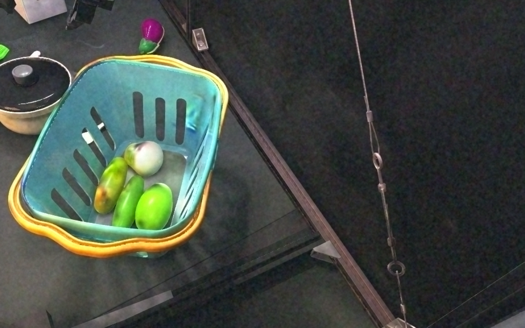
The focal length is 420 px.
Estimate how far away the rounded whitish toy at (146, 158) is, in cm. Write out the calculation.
Physical span ≈ 5.1 cm
Opposite edges: (131, 144), (159, 169)
Span in pixels = sqrt((159 - 131)^2 + (169 - 144)^2) = 38 px
Depth = focal length * physical span / span in pixels = 420 * 5.1 / 38 = 56.4 cm
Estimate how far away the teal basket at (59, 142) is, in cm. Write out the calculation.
Physical span ≈ 19.3 cm
Opposite edges: (38, 137), (212, 174)
Span in pixels = sqrt((212 - 38)^2 + (174 - 137)^2) = 178 px
Depth = focal length * physical span / span in pixels = 420 * 19.3 / 178 = 45.5 cm
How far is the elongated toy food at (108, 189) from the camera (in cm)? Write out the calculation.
Physical span ≈ 8.3 cm
Opposite edges: (98, 212), (124, 158)
Span in pixels = sqrt((124 - 98)^2 + (212 - 158)^2) = 60 px
Depth = focal length * physical span / span in pixels = 420 * 8.3 / 60 = 58.1 cm
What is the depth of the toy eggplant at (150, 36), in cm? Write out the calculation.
Physical span ≈ 3.5 cm
Opposite edges: (142, 36), (162, 38)
Span in pixels = sqrt((162 - 142)^2 + (38 - 36)^2) = 20 px
Depth = focal length * physical span / span in pixels = 420 * 3.5 / 20 = 73.5 cm
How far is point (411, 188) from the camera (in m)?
0.42
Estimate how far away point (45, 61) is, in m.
0.62
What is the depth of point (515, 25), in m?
0.28
